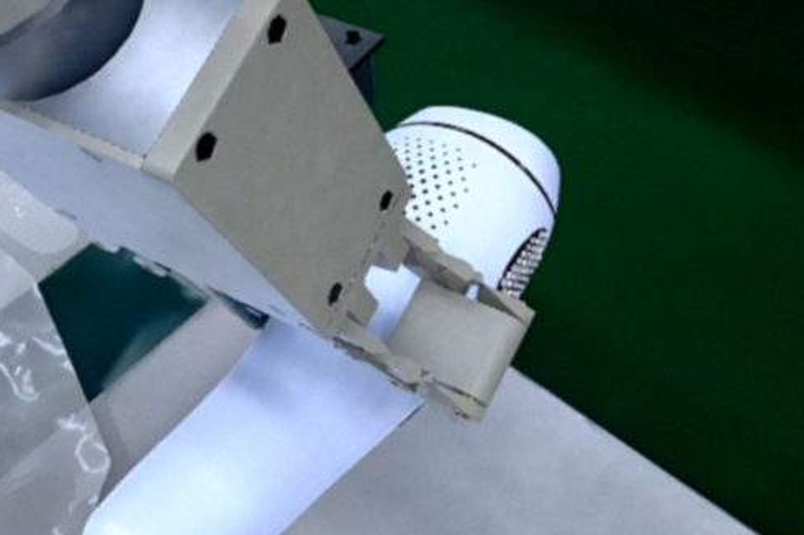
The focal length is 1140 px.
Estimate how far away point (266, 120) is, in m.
0.19
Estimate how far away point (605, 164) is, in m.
0.55
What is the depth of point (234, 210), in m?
0.19
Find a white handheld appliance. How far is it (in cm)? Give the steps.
Pixel: (195, 499)
Edges: (185, 420), (289, 525)
Span in the image = sqrt((289 - 185)^2 + (525 - 420)^2) = 148 px
Physical span ≈ 4.2 cm
Depth = focal length * physical span / span in the image = 1140 * 4.2 / 148 = 32.4 cm
